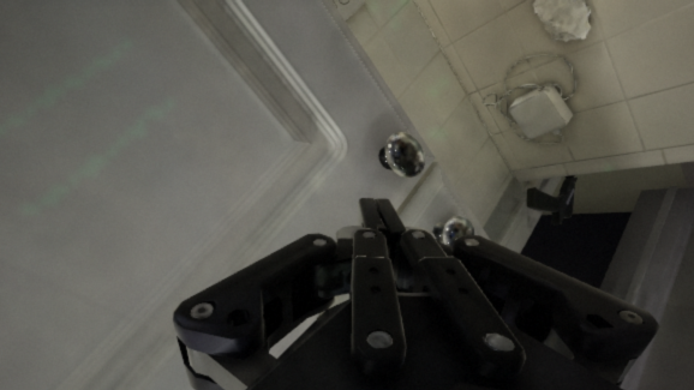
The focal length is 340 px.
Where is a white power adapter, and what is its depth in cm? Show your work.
Location: (534, 115)
Endpoints: (527, 92), (555, 134)
Apparent size = sqrt((555 - 527)**2 + (134 - 92)**2) = 50 px
Actual size ~ 10.0 cm
Depth = focal length * actual size / apparent size = 340 * 10.0 / 50 = 68.0 cm
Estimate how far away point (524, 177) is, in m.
0.80
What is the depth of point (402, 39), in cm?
63.9
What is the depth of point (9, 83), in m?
0.14
